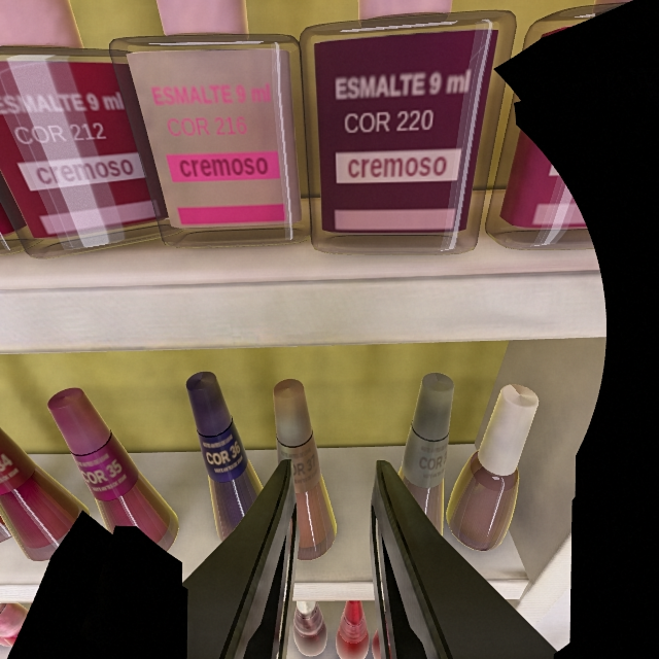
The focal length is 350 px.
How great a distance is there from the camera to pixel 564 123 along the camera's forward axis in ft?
0.045

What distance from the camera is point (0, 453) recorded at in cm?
13.3

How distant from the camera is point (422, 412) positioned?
119 mm

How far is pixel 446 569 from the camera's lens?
6.2 centimetres

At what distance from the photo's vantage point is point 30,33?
65 mm

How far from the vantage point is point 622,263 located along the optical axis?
14 millimetres

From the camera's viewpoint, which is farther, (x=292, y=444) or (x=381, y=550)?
(x=292, y=444)

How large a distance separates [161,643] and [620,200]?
25mm

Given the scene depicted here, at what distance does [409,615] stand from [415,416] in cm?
6.8

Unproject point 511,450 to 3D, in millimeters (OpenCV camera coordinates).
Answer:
(66, 44, 126)

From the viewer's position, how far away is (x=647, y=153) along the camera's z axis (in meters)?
0.014

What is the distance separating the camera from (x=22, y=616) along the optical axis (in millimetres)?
216

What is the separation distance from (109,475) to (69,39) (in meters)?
0.132

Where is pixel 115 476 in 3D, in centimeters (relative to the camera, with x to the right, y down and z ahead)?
(-8.2, 5.6, 13.2)

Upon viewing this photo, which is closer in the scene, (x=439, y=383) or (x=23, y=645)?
(x=23, y=645)

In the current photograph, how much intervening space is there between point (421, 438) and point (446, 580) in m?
0.066

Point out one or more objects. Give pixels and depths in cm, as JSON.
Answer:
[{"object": "tall purple bottle", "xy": [236, 499], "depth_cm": 14.5}, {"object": "small red bottle", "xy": [355, 626], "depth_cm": 19.7}, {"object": "tall pink bottle", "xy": [94, 452], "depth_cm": 12.4}, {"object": "nail polish bottle", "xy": [416, 80], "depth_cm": 5.8}]
